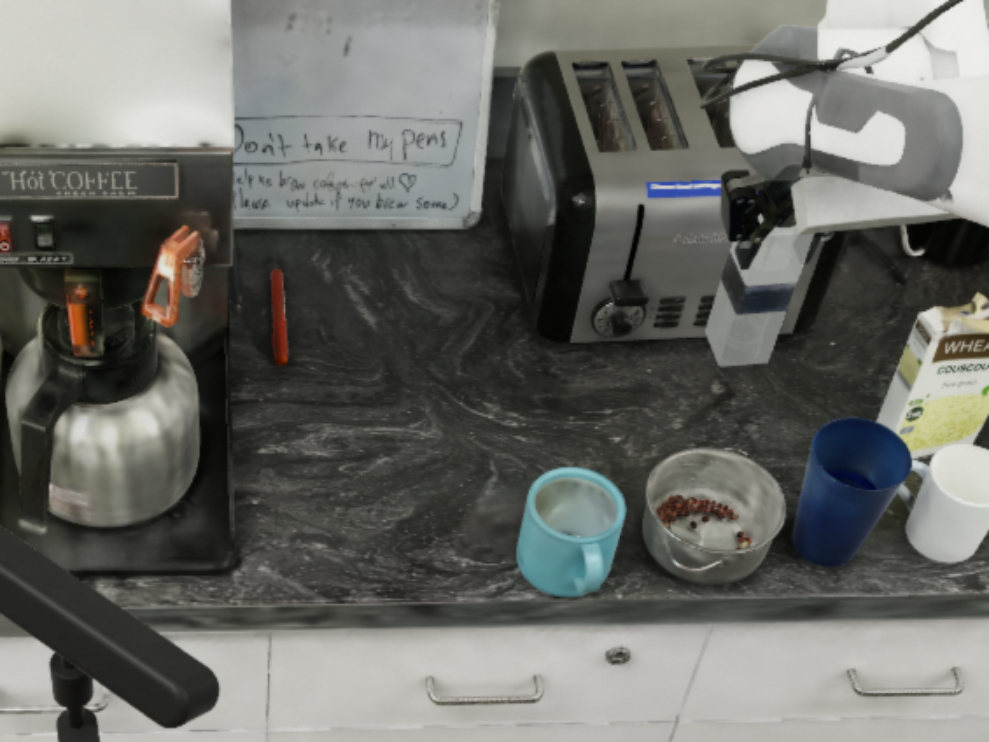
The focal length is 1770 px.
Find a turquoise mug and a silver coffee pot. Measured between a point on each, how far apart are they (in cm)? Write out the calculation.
Turquoise mug: pixel (569, 513), depth ~ 155.0 cm
Silver coffee pot: pixel (107, 431), depth ~ 146.4 cm
Gap across the image ~ 39.9 cm
Depth gap = 155.0 - 146.4 = 8.6 cm
Straight-line distance = sqrt(gap across the image**2 + depth gap**2) = sqrt(39.9**2 + 8.6**2) = 40.8 cm
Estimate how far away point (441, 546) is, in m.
1.565
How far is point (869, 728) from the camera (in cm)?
174.8
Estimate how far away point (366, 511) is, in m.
1.586
